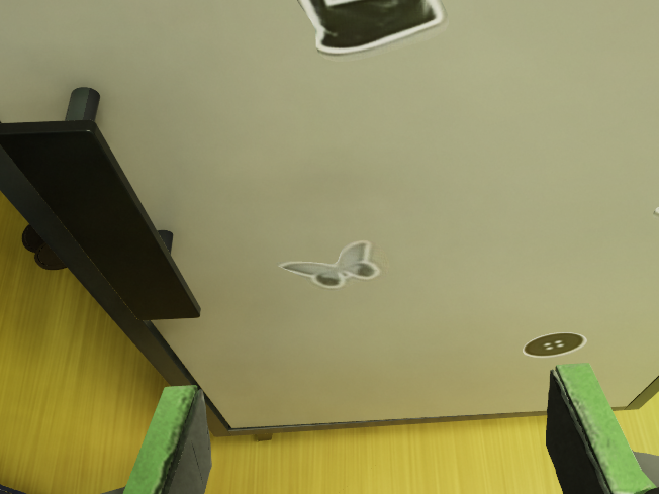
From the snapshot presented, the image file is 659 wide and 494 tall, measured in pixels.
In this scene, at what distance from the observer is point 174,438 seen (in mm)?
132

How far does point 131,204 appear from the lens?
9.76 inches

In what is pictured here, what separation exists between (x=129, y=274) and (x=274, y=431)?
1.234 feet

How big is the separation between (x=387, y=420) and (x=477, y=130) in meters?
0.406

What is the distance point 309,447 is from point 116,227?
53.8 cm

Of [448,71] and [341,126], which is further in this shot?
[341,126]

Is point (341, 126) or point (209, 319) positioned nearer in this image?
point (341, 126)

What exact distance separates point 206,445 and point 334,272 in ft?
0.721

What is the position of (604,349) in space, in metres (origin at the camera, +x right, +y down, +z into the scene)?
(0.199, 0.074, 0.476)

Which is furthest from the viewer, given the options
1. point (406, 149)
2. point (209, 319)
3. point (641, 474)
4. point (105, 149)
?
point (209, 319)

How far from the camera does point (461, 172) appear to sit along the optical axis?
0.290 meters

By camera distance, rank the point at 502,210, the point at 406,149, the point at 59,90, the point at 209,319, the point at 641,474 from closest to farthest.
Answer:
the point at 641,474 < the point at 59,90 < the point at 406,149 < the point at 502,210 < the point at 209,319

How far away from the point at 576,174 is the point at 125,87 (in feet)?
0.612

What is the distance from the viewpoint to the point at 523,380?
0.530 m

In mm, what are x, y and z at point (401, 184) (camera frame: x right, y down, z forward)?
(32, -27, 298)

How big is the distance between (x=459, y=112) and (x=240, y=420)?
421 millimetres

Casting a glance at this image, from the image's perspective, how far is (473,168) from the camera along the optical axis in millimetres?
288

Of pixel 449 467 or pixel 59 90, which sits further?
pixel 449 467

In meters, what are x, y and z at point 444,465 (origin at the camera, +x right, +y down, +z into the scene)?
(0.124, 0.237, 0.723)

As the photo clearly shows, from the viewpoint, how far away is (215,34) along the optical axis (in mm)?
226

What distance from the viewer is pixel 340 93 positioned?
24.9 centimetres

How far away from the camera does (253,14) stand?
0.219 m

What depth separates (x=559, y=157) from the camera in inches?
11.09
